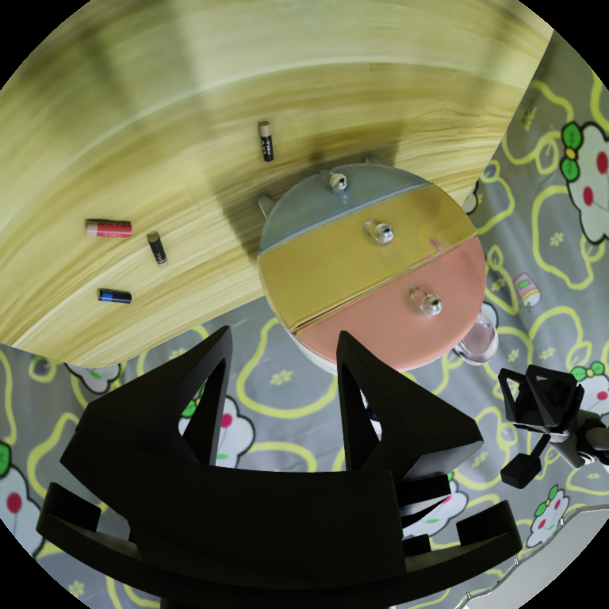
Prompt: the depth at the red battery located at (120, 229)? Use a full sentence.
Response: The camera is separated from the red battery located at (120, 229) by 8.0 inches.

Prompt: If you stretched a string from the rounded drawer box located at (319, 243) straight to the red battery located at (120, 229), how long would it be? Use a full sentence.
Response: The Euclidean distance from the rounded drawer box located at (319, 243) to the red battery located at (120, 229) measures 7.9 inches.

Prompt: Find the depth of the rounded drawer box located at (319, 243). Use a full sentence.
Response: From the lens, the rounded drawer box located at (319, 243) is about 9.1 inches away.

